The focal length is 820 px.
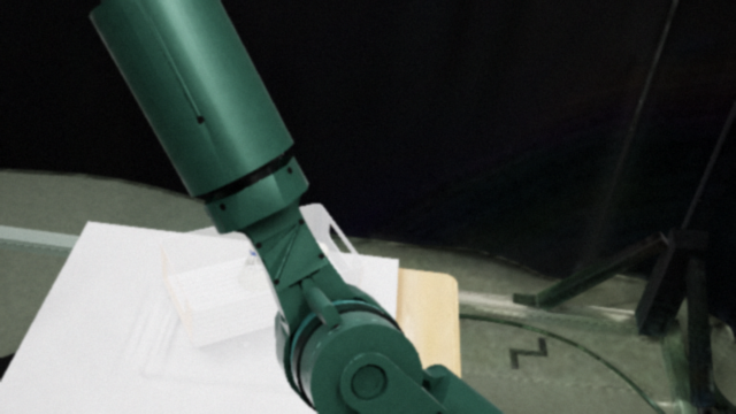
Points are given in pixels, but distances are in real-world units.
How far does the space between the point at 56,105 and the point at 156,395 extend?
153.1 centimetres

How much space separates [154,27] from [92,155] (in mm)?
2146

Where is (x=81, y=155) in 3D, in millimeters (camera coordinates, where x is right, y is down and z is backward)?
(-856, -153, -2443)

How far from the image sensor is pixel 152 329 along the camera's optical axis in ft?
3.71

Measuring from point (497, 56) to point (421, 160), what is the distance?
1.161 feet

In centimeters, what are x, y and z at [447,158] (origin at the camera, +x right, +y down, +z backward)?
(21.6, -13.2, -221.4)

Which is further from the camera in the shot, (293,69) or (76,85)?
(76,85)

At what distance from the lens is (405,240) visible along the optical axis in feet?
7.81

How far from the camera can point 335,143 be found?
2196 millimetres

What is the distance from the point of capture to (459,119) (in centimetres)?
214.2

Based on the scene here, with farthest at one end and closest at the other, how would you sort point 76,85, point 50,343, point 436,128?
point 76,85 > point 436,128 > point 50,343

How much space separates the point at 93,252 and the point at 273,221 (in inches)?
33.93

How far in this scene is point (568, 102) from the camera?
204.5 centimetres

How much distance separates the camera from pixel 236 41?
0.44 m

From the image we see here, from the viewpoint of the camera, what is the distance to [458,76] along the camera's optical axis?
2068 mm

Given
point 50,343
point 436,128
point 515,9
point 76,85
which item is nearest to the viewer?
point 50,343

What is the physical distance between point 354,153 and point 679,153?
84.3 centimetres

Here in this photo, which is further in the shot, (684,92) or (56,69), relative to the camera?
(56,69)

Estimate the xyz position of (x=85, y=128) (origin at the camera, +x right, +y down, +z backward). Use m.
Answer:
(-0.822, -0.229, -2.383)

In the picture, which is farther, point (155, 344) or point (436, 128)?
point (436, 128)

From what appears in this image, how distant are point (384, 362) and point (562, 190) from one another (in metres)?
1.82

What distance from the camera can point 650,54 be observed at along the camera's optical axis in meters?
1.89

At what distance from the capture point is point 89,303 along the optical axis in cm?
115.7
